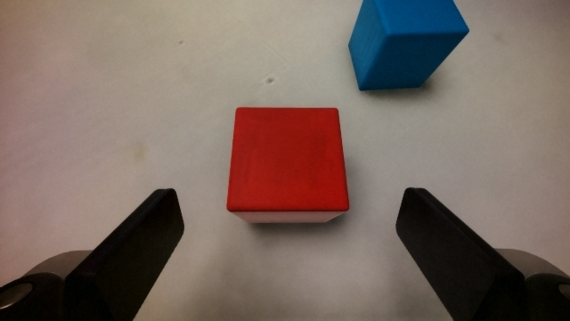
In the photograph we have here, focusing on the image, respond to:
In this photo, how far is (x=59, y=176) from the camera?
13.8cm

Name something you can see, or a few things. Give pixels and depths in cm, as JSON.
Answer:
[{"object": "blue cube", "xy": [384, 47], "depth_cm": 12.9}, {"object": "red cube", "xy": [285, 155], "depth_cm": 9.2}]

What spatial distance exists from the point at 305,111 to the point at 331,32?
13.3 cm

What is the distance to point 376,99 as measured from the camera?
0.540 ft

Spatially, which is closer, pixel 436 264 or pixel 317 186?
pixel 436 264

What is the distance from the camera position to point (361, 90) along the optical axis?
16.5cm

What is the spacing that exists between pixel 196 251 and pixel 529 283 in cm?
13.2

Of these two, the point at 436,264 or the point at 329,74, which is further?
the point at 329,74

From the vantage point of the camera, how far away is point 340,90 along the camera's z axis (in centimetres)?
16.7

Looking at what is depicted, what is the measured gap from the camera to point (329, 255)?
0.123 metres

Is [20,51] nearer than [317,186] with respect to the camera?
No

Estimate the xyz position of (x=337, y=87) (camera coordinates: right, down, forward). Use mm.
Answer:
(41, -58, 168)

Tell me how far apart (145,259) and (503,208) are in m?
0.195

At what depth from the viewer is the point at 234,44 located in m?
0.184

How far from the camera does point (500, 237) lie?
0.128 meters

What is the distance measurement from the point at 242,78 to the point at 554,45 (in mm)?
278

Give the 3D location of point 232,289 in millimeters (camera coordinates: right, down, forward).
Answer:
(-29, 71, 116)

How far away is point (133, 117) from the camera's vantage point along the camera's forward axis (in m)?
0.155
